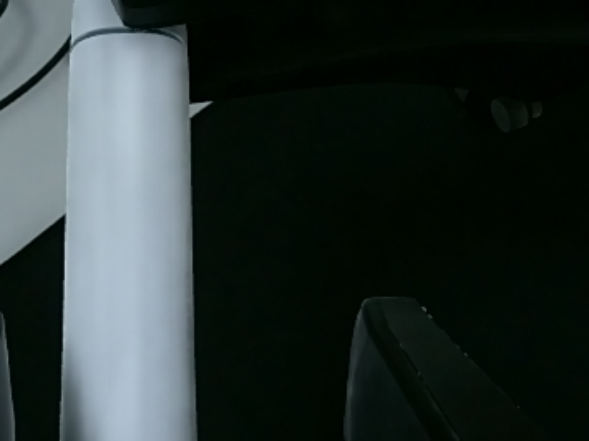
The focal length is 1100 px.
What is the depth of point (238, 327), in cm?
29.1
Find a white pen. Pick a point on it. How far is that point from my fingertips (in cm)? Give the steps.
Where the fingertips would meet: pixel (180, 378), depth ≈ 12.0 cm
White pen: pixel (138, 244), depth ≈ 12.8 cm
Ahead = object depth - fingertip depth = 12.8 - 12.0 = 0.8 cm
Right of the fingertips ≈ -0.5 cm
Down from the fingertips ≈ -1.4 cm
Distance = sqrt(ahead^2 + right^2 + down^2) = sqrt(0.8^2 + (-0.5)^2 + (-1.4)^2) = 1.7 cm
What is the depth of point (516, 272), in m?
0.301
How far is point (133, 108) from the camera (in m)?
0.135
